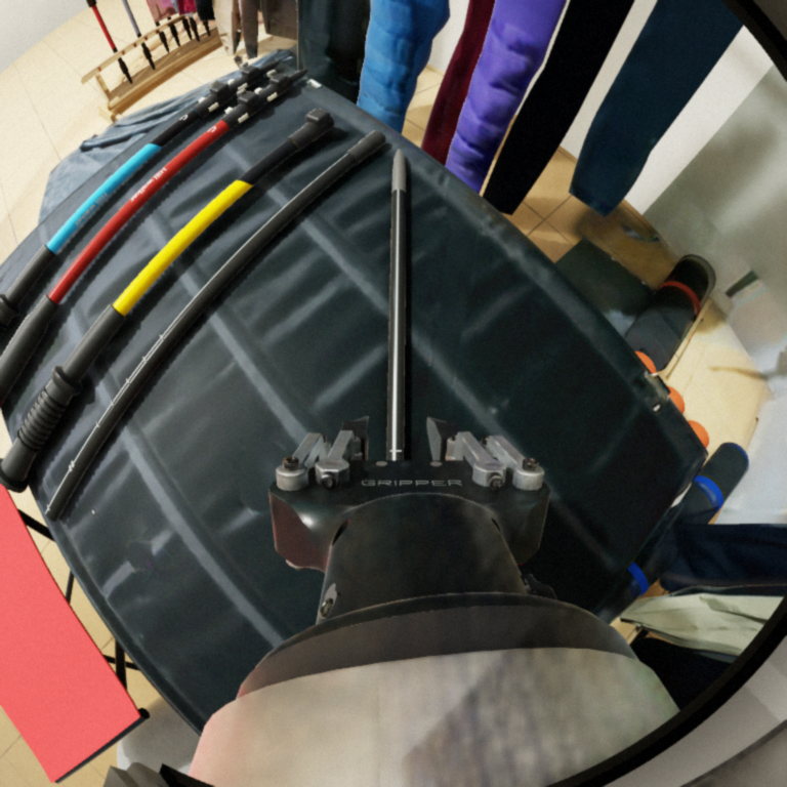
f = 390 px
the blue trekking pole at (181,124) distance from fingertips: 44.2 cm.
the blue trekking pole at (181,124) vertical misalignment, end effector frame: Up: 30.8 cm.
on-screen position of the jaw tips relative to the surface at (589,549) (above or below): Above.
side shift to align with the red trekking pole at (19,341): Left: 38.5 cm.
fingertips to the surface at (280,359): Left: 9.2 cm, then up: 2.7 cm, then forward: 8.3 cm.
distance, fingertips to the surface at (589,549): 20.7 cm.
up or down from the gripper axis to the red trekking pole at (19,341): Up.
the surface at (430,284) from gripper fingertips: 14.7 cm.
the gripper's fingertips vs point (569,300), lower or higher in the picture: Lower.
